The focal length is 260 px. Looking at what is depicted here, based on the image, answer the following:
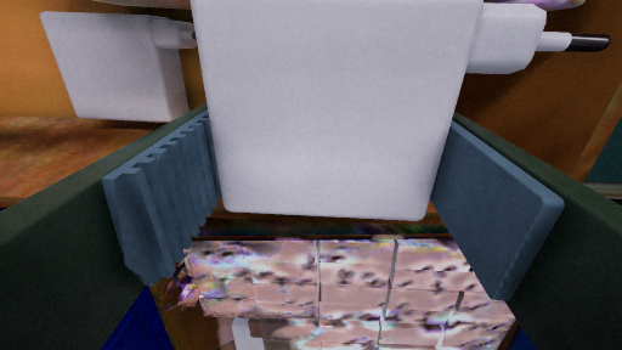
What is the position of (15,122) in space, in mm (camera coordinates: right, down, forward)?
(-210, -37, 187)

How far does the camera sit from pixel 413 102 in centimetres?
6.3

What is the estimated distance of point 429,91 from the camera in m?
0.06

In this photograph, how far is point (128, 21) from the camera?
0.14 meters

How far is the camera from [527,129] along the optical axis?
0.11 metres

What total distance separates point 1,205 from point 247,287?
20.2 cm

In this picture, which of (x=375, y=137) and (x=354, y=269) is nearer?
(x=375, y=137)

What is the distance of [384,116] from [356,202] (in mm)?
26

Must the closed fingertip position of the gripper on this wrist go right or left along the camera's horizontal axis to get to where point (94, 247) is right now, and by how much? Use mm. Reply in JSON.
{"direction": "left", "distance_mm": 37}

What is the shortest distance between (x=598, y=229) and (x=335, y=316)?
294mm

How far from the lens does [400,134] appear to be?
0.07 metres

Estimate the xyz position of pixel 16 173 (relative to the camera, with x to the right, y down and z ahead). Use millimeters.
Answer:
(-142, -1, 127)

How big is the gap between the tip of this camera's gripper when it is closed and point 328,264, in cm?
19.5

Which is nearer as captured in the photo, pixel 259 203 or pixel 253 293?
pixel 259 203

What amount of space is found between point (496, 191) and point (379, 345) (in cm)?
31.9

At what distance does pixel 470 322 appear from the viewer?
0.28m

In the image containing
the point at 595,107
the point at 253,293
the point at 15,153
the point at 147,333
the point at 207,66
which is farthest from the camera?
the point at 147,333

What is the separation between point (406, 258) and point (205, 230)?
18.7cm

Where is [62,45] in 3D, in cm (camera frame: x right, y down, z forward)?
(-14.0, -7.3, 14.8)

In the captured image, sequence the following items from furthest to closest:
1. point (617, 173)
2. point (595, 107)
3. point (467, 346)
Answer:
point (467, 346)
point (617, 173)
point (595, 107)

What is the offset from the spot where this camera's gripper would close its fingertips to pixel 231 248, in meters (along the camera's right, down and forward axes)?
(-0.081, 0.080, 0.169)

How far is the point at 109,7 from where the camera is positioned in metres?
0.16

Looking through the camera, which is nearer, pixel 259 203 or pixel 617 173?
pixel 259 203

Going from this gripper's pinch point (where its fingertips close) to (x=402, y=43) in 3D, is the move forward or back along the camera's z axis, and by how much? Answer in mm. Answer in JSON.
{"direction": "back", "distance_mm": 28}

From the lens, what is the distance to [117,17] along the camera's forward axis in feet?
0.46

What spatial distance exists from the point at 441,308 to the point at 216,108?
0.30m

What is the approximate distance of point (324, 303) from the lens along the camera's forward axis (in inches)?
10.87
